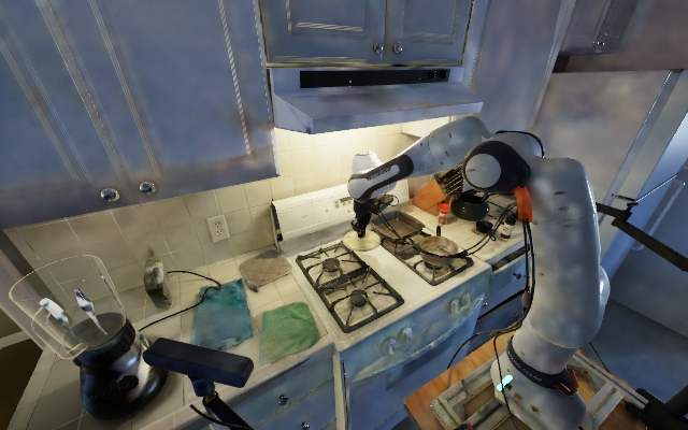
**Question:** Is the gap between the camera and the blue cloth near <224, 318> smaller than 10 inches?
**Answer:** Nope

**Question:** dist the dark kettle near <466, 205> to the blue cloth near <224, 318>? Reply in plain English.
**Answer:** 50.1 inches or so.

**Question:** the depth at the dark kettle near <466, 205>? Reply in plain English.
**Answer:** About 55.1 inches from the camera.

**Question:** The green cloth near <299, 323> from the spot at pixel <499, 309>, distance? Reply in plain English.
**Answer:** roughly 51.6 inches

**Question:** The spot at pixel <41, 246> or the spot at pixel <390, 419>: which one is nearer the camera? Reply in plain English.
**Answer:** Looks like the spot at pixel <41, 246>.

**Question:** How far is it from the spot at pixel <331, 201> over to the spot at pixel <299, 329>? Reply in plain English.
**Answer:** Close to 22.8 inches.

